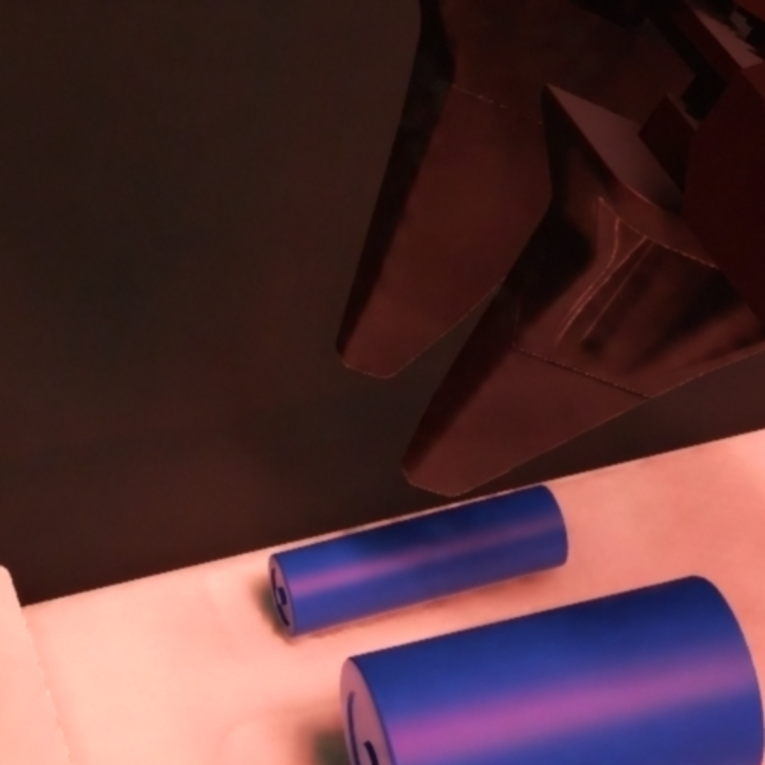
- Estimate the distance between the camera and the thin blue rod at <371, 555>. [millimeters]
- 432 millimetres
- open gripper how much for the thin blue rod at <371, 555>? [millimeters]
- 14 millimetres
- What's the end-to-end length of the thin blue rod at <371, 555>? [millimeters]
- 51 millimetres
